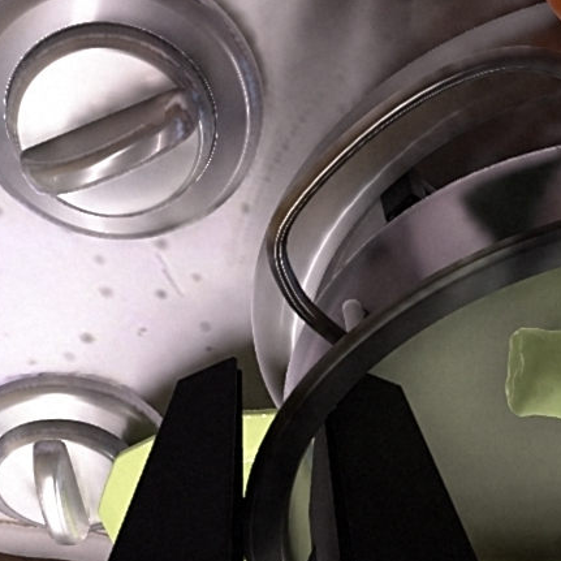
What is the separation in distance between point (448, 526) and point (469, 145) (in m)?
0.08

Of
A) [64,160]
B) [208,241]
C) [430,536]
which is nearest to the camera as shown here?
[430,536]

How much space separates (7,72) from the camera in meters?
0.15

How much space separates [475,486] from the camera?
0.482ft

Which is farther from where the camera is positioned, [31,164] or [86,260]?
[86,260]

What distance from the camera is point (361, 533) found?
91 mm

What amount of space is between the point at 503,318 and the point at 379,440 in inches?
1.36

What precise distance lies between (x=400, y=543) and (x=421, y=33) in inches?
3.61

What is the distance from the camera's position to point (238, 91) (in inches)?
5.93

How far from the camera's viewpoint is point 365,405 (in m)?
0.11

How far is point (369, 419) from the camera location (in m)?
0.10

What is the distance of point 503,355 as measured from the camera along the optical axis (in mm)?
131

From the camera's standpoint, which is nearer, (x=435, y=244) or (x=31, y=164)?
(x=435, y=244)

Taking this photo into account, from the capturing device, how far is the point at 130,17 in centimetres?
14.2

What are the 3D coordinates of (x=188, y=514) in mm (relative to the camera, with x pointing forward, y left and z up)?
(92, 10, -24)

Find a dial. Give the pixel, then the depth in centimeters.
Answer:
(73,453), 19.6 centimeters

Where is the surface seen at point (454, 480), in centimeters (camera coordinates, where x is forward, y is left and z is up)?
(14.6, -2.8, -3.2)

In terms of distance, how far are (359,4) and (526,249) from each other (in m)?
0.07
